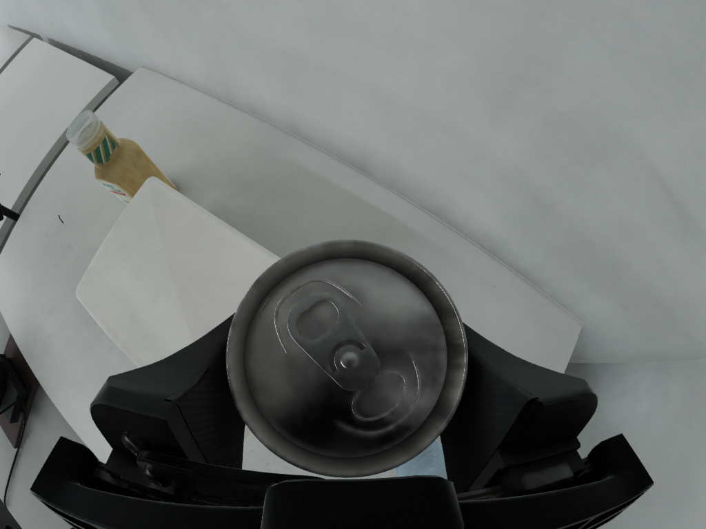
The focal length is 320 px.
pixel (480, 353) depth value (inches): 3.0
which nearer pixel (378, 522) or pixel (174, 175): pixel (378, 522)
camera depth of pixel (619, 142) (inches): 6.3
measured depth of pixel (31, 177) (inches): 16.4
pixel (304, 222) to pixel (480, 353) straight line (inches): 14.3
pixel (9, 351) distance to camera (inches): 13.6
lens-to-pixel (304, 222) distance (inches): 16.4
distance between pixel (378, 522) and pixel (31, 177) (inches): 33.3
